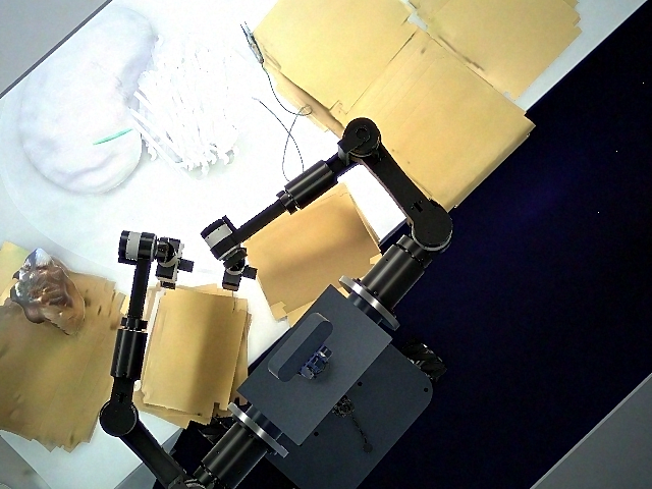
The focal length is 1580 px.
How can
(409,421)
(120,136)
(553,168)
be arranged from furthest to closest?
(553,168)
(409,421)
(120,136)

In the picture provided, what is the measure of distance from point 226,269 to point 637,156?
72.44 inches

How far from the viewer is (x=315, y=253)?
3994 mm

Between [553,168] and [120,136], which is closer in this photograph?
[120,136]

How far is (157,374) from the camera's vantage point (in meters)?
3.945

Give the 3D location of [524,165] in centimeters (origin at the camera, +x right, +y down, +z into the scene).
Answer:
(60.9, -24.3, 485.5)

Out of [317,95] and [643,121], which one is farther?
[643,121]

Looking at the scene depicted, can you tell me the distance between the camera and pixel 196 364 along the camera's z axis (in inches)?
155.51

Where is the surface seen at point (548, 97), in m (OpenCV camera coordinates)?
(0.688, -0.455, 4.883)

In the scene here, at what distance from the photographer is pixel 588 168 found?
4858 millimetres

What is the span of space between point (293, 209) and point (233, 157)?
0.506m

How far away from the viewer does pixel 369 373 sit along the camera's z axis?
449.3 centimetres

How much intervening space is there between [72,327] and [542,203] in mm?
1635

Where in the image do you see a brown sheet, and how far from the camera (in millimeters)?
(201, 360), 3952 millimeters

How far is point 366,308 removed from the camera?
11.265ft

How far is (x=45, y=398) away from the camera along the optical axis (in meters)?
3.900

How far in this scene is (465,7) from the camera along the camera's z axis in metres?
4.079

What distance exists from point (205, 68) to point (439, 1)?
631 millimetres

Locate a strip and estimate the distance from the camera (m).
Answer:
[212, 125], 3.965 m
